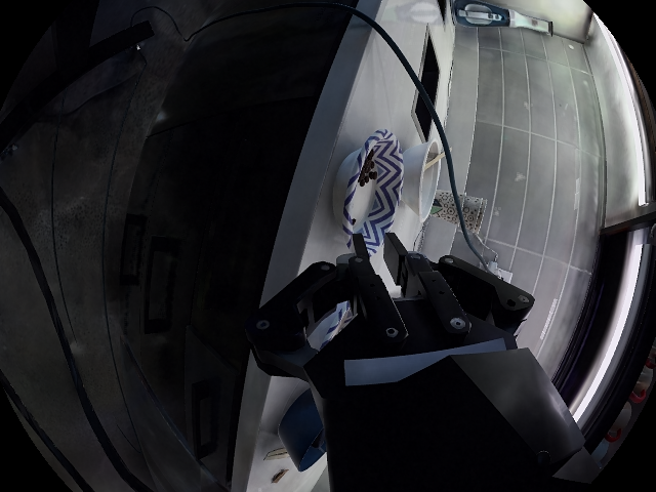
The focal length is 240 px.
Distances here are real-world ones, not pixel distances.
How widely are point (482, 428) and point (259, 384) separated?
0.288 m

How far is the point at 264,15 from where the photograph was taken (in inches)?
13.53

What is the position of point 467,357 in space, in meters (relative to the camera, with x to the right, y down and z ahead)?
(0.030, 0.024, 0.043)

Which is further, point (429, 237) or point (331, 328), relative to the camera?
point (429, 237)

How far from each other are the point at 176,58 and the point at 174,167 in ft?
2.141

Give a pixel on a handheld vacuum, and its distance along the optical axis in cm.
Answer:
(463, 16), 55.4 cm

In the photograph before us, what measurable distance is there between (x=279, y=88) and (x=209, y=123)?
6.93 inches

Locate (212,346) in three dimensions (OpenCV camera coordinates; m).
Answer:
(-0.170, 0.149, 0.311)

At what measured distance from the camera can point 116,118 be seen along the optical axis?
53.9cm

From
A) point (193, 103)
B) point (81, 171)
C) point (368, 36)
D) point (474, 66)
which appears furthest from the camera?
point (474, 66)

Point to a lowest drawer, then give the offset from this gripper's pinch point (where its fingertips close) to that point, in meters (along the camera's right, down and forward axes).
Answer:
(129, 313), offset (-0.663, 0.214, 0.403)

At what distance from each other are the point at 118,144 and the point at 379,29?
0.892m

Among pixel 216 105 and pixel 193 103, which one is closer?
pixel 216 105

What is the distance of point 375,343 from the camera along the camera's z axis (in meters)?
0.075

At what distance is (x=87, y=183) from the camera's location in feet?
1.729

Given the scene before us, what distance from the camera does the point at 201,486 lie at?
343mm

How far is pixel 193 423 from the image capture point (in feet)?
0.977

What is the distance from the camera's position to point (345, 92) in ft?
0.738

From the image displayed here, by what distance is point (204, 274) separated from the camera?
0.276m
